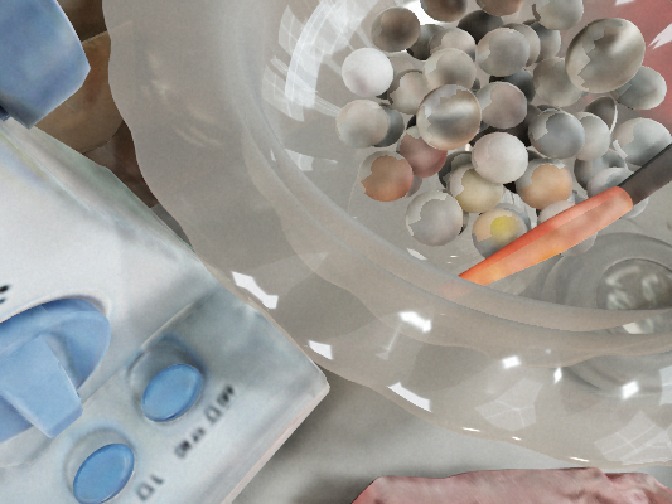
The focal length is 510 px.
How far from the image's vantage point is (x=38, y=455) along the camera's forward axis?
0.167 meters

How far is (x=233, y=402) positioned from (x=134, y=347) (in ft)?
0.124

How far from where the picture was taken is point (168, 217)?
259 millimetres

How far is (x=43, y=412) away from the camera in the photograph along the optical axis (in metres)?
0.115

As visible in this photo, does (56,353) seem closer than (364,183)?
Yes

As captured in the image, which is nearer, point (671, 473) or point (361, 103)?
point (361, 103)

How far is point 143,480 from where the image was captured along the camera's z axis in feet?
0.540

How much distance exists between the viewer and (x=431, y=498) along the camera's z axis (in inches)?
6.62

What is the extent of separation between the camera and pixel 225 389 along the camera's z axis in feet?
0.570

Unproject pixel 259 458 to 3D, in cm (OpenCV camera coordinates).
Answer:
(-2.9, 7.7, 19.1)

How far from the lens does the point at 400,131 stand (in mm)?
174

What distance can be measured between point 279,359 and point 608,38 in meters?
0.137

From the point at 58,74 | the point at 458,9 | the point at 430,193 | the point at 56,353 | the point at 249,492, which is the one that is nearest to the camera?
the point at 58,74

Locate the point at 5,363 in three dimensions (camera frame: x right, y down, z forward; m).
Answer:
(-0.067, 0.023, 0.104)

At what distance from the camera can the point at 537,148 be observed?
159 millimetres

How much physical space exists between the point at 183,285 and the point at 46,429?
2.23 inches

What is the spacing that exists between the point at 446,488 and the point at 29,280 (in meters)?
0.138
